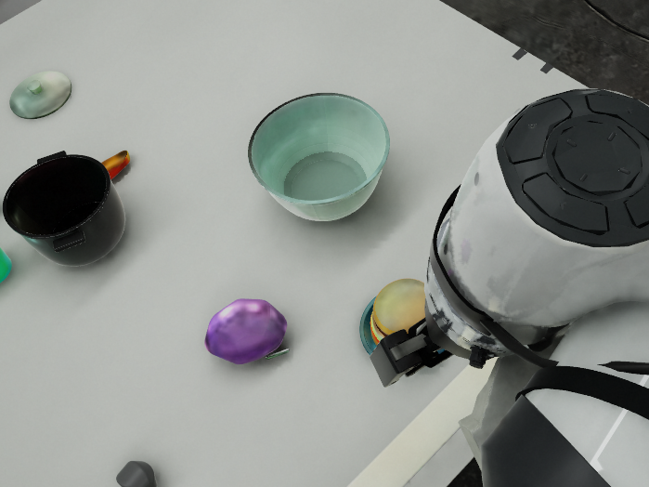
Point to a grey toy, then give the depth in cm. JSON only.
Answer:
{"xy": [130, 480], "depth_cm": 59.9}

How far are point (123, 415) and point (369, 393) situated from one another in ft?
0.853

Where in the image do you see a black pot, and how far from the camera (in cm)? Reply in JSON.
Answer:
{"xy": [64, 225], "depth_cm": 80.1}

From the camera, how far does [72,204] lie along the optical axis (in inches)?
31.89

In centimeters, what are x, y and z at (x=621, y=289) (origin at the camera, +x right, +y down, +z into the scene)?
(11.7, 1.8, 24.4)

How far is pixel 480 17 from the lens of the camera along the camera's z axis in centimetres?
200.9

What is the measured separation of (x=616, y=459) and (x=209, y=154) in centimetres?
69.0

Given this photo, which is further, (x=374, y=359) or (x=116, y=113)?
(x=116, y=113)

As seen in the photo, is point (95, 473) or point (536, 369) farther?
point (95, 473)

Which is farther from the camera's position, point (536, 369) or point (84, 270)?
point (84, 270)

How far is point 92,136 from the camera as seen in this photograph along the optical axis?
2.879 feet

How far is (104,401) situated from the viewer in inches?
26.75

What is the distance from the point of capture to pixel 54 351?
71.8 cm

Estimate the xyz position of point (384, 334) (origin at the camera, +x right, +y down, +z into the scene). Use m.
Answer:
(0.060, 0.090, 0.624)

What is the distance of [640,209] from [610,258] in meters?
0.020

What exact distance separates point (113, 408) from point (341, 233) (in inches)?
12.37

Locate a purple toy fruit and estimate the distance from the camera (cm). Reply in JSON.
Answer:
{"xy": [240, 339], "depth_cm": 63.7}

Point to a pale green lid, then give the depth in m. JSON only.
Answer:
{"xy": [57, 89], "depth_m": 0.920}

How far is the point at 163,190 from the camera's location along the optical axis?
0.813 metres

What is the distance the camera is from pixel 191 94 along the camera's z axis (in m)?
0.893

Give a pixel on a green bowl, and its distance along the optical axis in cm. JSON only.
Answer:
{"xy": [305, 161], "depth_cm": 80.0}

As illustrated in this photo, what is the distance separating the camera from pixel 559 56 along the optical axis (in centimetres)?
188.3
